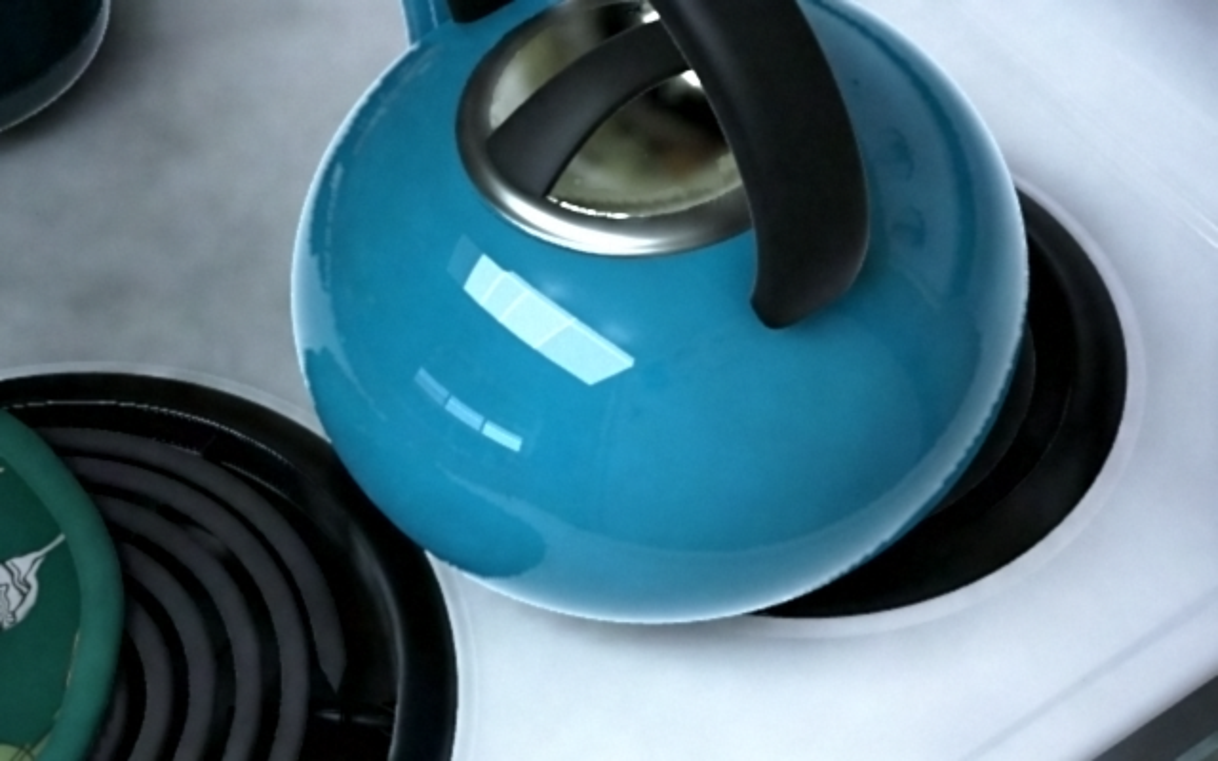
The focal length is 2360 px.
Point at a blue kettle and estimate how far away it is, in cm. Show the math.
Position in the image: (431, 364)
Edge pixels: (291, 311), (1025, 311)
Apparent span = 1025 - 291 = 734 px
Real span ≈ 19.3 cm
Depth = focal length · real span / apparent span = 2360 · 19.3 / 734 = 62.1 cm
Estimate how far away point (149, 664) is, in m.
0.644
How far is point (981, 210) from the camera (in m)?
0.614
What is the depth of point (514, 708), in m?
0.640
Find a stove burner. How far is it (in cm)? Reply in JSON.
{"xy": [383, 718], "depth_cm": 64.2}
